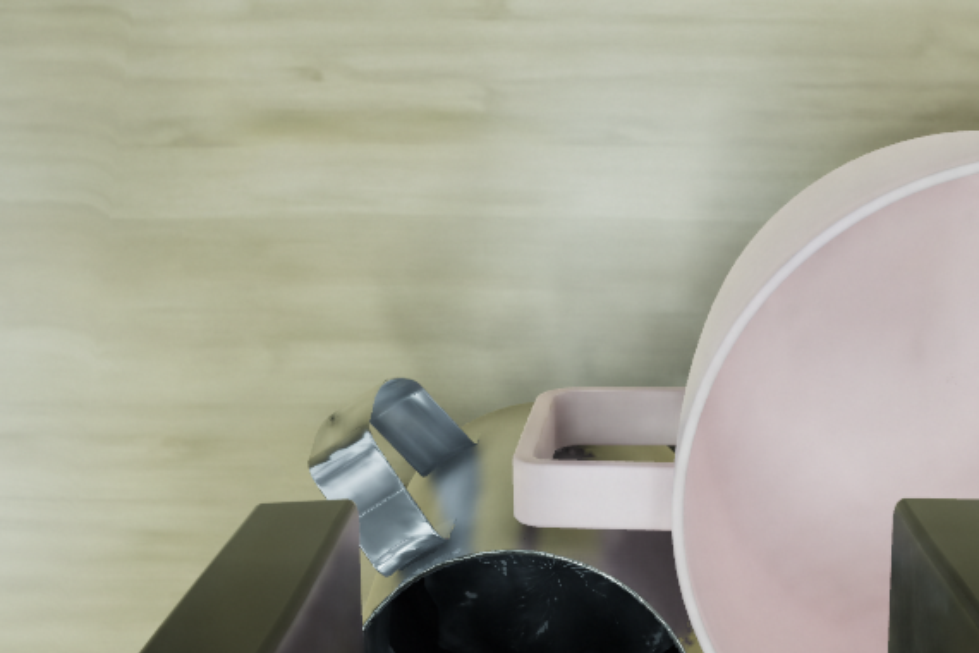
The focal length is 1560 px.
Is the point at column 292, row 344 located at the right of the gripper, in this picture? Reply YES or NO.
NO

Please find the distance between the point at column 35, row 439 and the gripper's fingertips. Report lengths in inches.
It measures 11.2 in.

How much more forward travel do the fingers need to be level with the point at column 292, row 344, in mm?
242 mm or so.

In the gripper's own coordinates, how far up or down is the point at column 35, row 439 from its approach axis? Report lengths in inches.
Move the gripper 1.8 in down.

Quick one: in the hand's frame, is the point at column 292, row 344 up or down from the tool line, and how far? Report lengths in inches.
It's 0.9 in down.

